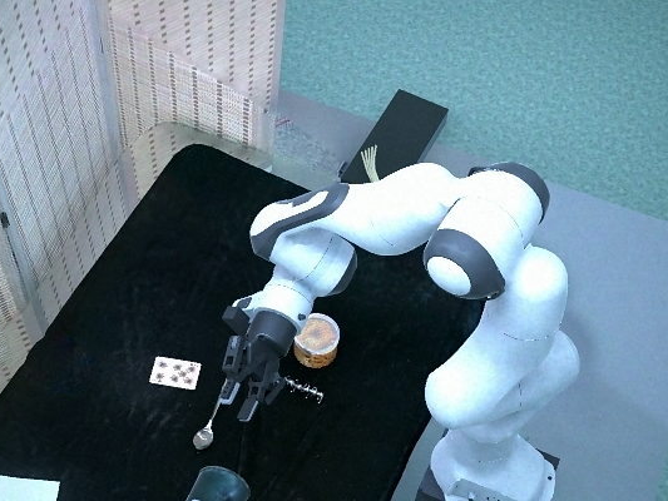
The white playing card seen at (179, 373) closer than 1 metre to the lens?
No.
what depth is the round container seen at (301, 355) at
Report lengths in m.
2.17 metres.
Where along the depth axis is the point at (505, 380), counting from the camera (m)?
1.69 metres.
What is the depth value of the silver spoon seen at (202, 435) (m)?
2.09 metres.
